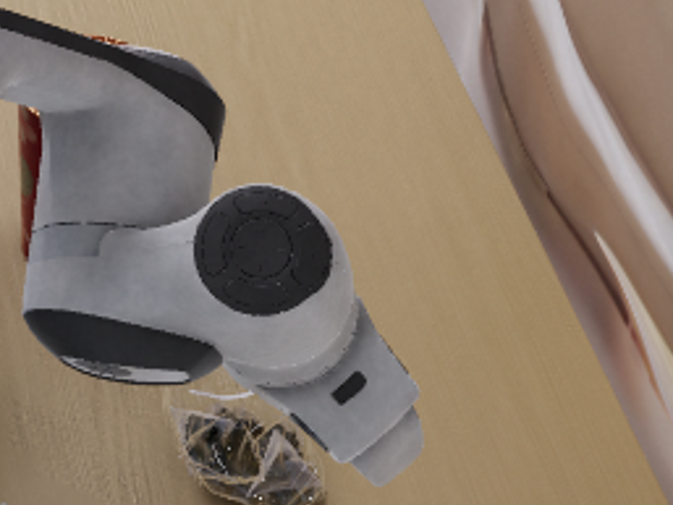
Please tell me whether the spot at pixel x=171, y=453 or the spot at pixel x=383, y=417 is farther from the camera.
The spot at pixel x=171, y=453 is farther.
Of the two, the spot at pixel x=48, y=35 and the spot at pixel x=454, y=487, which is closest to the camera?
The spot at pixel x=48, y=35 is closer to the camera.
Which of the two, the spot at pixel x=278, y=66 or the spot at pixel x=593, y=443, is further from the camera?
That's the spot at pixel x=278, y=66.
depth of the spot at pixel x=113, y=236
About 3.7 feet from the camera.
